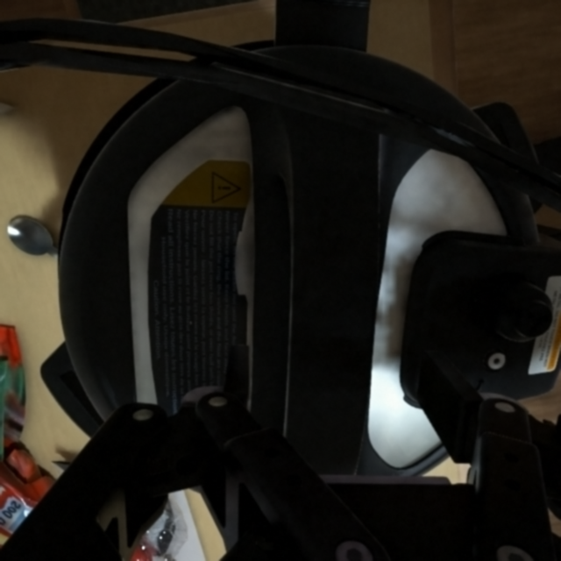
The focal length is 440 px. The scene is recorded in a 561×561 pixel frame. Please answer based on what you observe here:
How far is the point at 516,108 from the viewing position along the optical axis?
1.178 m

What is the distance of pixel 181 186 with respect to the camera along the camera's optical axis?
0.199 metres

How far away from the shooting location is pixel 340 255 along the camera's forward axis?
0.526ft

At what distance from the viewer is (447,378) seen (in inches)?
5.53

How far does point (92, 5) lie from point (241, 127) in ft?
2.315

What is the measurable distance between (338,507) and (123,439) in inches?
2.00

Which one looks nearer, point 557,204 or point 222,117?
point 557,204

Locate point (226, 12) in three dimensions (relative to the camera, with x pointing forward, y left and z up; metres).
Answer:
(0.425, 0.052, 0.260)

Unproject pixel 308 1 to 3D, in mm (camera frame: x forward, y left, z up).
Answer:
(209, -13, 133)

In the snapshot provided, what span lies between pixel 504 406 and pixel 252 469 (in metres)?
0.073

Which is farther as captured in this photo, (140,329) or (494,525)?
(140,329)

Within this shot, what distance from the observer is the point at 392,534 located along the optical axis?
7.9cm

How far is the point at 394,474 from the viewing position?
0.816 ft

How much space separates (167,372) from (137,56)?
15.1 centimetres

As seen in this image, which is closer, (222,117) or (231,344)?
(222,117)

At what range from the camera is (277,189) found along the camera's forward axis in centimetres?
19.2

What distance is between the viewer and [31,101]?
17.08 inches
